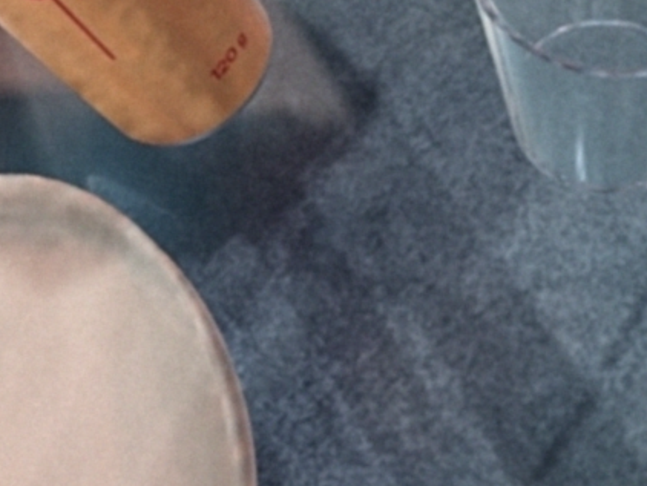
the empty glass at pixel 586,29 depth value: 20.3cm.
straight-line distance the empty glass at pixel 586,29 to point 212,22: 10.9cm.
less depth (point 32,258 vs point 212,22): Point 212,22.
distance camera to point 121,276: 22.6cm.
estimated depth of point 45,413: 22.0cm.
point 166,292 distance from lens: 21.8cm.
